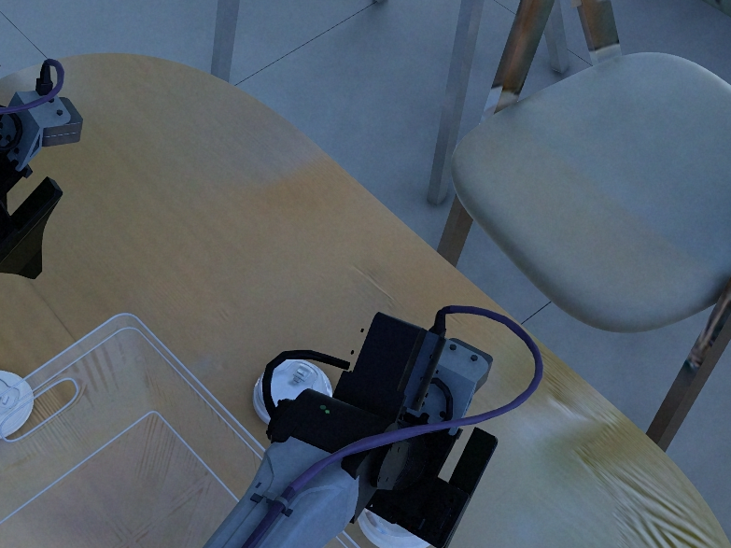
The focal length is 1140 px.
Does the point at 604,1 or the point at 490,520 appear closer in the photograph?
the point at 490,520

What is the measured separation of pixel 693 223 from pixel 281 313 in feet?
1.913

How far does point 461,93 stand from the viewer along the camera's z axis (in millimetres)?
1957

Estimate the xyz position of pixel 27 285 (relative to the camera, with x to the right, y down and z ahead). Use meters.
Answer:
(-0.379, 0.013, 1.271)

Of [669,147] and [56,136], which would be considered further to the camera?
[669,147]

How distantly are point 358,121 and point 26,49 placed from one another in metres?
0.753

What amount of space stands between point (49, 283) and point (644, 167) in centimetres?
79.5

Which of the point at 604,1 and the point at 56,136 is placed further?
the point at 604,1

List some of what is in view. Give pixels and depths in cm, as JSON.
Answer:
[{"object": "chair", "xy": [595, 162], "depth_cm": 156.4}]

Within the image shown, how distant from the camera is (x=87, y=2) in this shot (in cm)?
249.4

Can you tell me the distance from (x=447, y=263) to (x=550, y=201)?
12.78 inches

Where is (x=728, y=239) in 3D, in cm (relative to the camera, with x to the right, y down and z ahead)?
(46.1, -4.4, 147.2)

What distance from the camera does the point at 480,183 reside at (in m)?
1.567

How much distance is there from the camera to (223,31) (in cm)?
218.6

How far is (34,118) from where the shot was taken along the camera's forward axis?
101.1cm

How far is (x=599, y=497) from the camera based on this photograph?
1084 millimetres

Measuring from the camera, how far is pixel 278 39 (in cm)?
238.7

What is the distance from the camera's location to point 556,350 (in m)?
1.887
